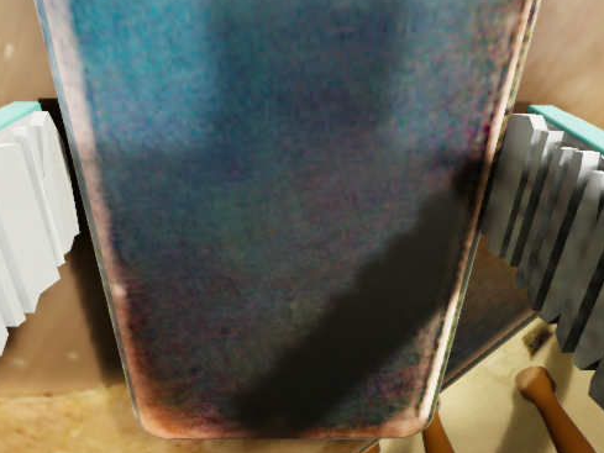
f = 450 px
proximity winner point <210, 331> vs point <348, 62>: point <348, 62>
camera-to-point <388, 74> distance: 2.7 inches
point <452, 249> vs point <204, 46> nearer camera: point <204, 46>
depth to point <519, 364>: 48.3 inches
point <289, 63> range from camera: 2.6 inches
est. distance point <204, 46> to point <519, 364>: 53.5 inches
